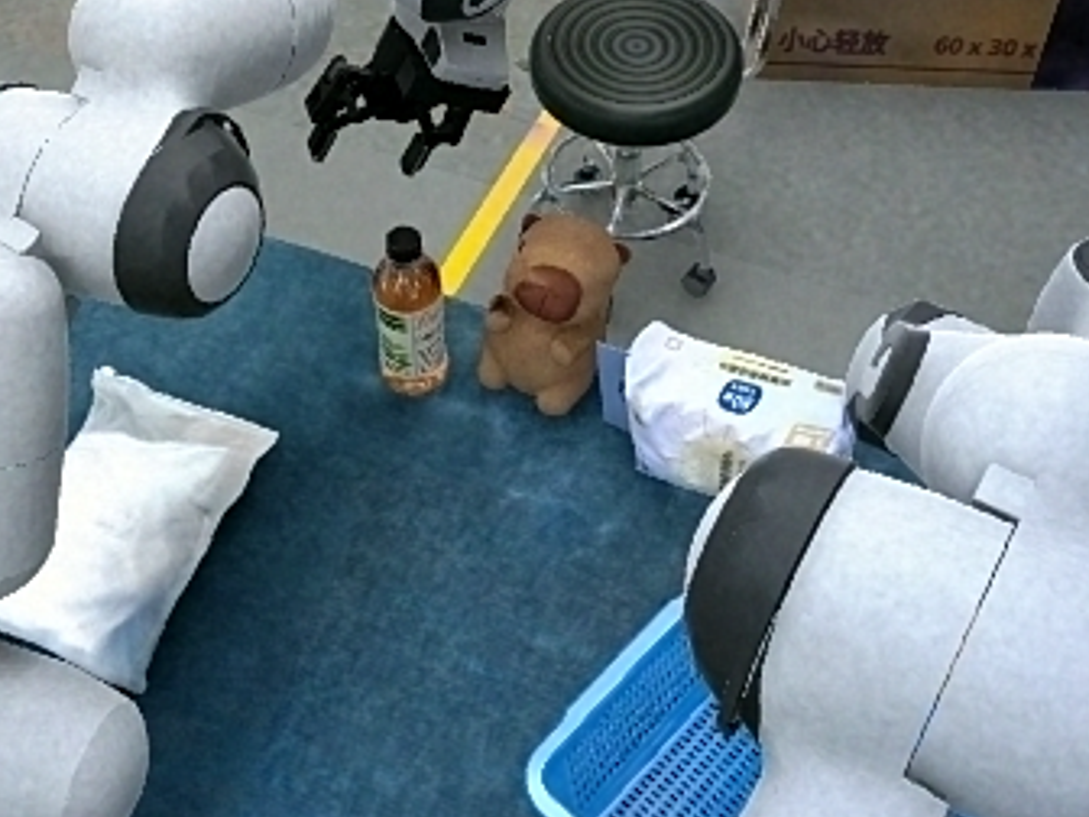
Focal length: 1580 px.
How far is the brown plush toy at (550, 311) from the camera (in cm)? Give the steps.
Actual span ≈ 10.4 cm
Edges: (499, 294), (605, 330)
Span in the image = √((605 − 499)² + (330 − 294)²) = 112 px
Distance from the camera = focal length × actual span ÷ span in the image = 1580 × 10.4 ÷ 112 = 146.7 cm
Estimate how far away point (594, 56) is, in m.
2.26
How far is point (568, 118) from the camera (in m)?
2.22
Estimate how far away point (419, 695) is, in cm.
131.7
